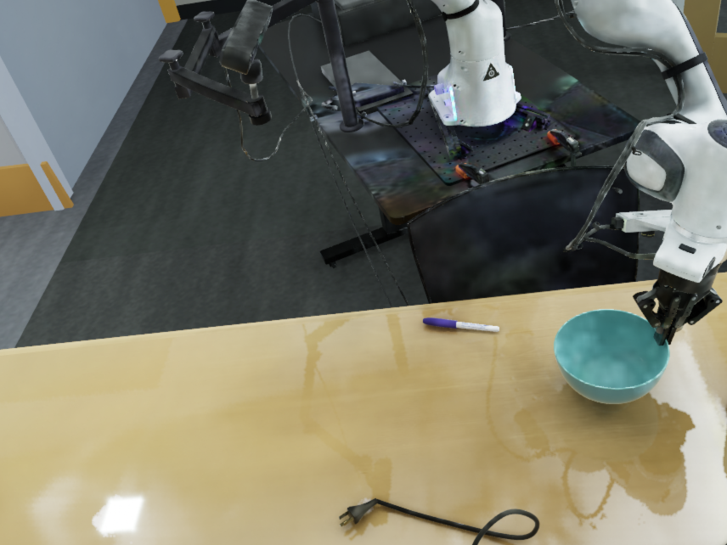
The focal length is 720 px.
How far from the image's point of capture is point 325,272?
2.753m

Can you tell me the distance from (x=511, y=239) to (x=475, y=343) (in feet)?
0.866

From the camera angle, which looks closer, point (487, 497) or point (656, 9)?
point (656, 9)

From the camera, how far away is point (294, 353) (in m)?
1.336

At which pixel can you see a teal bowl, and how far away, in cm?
[600,351], 117.8 cm

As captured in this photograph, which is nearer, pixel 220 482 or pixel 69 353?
pixel 220 482

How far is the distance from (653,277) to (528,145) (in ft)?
3.768

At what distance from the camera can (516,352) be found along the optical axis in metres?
1.243

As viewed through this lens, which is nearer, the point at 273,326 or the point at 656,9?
the point at 656,9

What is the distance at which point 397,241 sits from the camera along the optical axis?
281.6 centimetres

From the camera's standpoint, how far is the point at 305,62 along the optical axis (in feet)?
6.765

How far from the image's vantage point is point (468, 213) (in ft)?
4.558

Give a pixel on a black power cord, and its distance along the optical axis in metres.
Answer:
[357, 514], 1.037 metres

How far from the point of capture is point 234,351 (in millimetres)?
1367

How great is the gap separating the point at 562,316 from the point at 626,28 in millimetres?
522

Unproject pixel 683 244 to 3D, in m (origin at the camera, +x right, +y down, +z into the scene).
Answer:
(0.423, -0.036, 0.940)

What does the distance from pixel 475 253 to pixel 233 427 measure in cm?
56.9

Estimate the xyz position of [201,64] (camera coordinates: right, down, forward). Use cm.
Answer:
(-28.6, -36.7, 128.8)

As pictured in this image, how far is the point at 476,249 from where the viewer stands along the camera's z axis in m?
1.420
